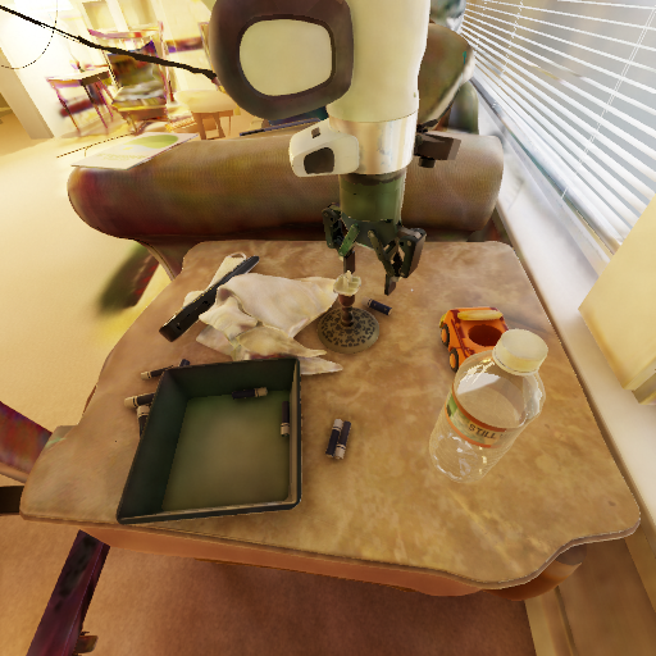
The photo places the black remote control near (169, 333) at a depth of 45.1 centimeters.
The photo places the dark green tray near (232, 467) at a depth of 36.0 centimeters.
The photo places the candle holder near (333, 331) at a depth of 47.5 centimeters.
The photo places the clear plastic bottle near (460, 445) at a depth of 27.9 centimeters.
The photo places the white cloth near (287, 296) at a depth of 47.7 centimeters.
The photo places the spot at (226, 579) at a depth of 75.6 centimeters.
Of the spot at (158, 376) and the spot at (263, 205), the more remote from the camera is the spot at (263, 205).
